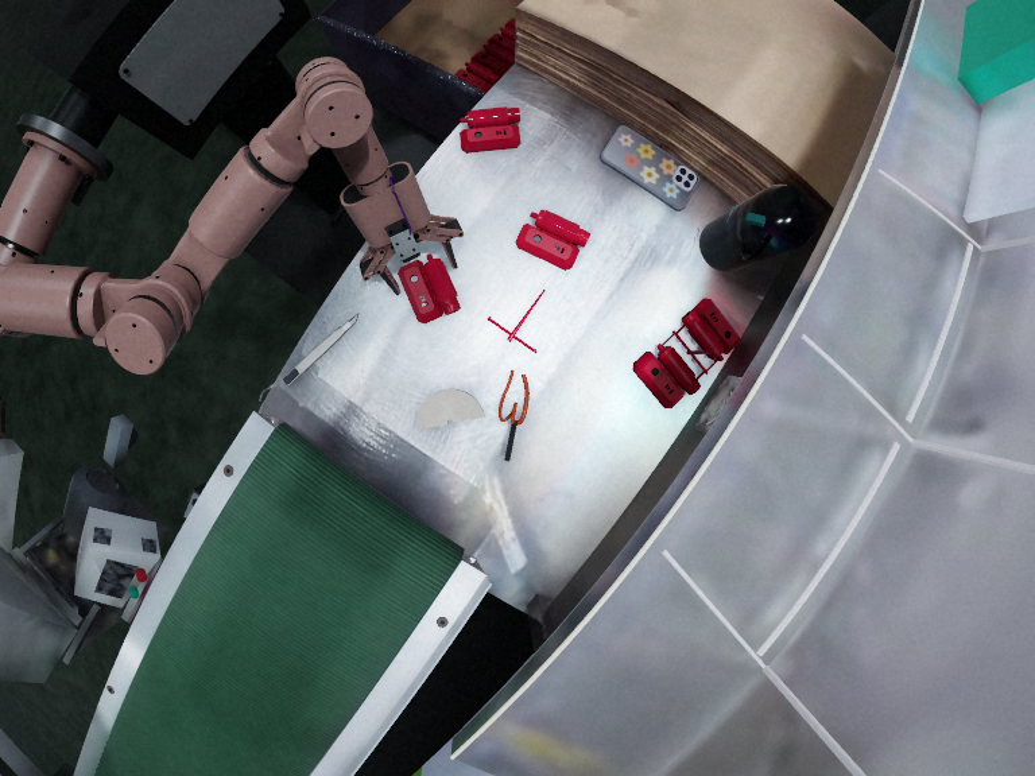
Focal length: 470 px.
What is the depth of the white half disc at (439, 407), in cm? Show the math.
True size ≈ 8.8 cm
Opposite edges: (417, 412), (476, 400)
Apparent size = √((476 − 417)² + (412 − 400)²) = 60 px
Depth = focal length × true size / apparent size = 470 × 8.8 / 60 = 68.9 cm
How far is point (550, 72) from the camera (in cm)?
63.6
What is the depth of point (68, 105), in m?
0.307
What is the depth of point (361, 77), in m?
0.937
